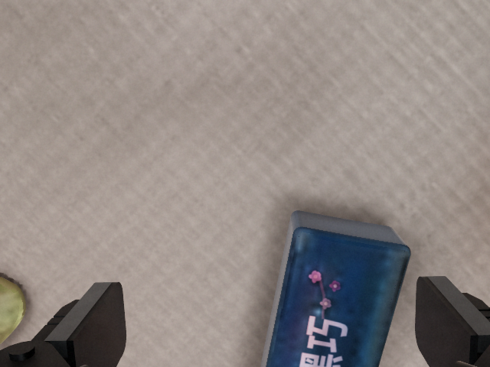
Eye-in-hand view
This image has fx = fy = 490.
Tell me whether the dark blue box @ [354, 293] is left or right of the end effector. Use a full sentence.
With respect to the fingers, the dark blue box @ [354, 293] is located on the right.

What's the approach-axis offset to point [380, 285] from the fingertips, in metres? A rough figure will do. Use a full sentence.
Moving straight along its axis, the tool tip reaches the level of point [380, 285] after 0.08 metres.

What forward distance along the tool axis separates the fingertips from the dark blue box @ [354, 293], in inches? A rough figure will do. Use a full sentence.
Projected onto the approach axis, the distance from the fingertips to the dark blue box @ [354, 293] comes to 3 inches.

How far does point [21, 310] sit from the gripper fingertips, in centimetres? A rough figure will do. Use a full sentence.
The separation between the fingertips and point [21, 310] measures 19 centimetres.

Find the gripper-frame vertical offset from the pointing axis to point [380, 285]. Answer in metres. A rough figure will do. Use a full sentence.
The up/down move of the end effector in its own frame that lines it up with point [380, 285] is 0.03 metres down.

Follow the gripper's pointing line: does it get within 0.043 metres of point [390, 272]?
no

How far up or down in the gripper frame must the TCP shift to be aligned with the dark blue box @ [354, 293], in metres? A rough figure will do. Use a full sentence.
For the arm to point straight at the dark blue box @ [354, 293], its up/down shift in the gripper's frame is 0.03 metres down.

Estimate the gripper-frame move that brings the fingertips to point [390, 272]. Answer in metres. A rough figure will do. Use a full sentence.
In the end effector's own frame, reaching point [390, 272] takes a move of 0.06 metres right, 0.02 metres down and 0.08 metres forward.

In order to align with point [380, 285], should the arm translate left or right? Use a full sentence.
With the gripper as reference, point [380, 285] sits to the right.

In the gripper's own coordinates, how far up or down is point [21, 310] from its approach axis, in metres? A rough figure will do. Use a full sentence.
The gripper's vertical error to point [21, 310], expressed in its own frame, is 0.06 metres down.

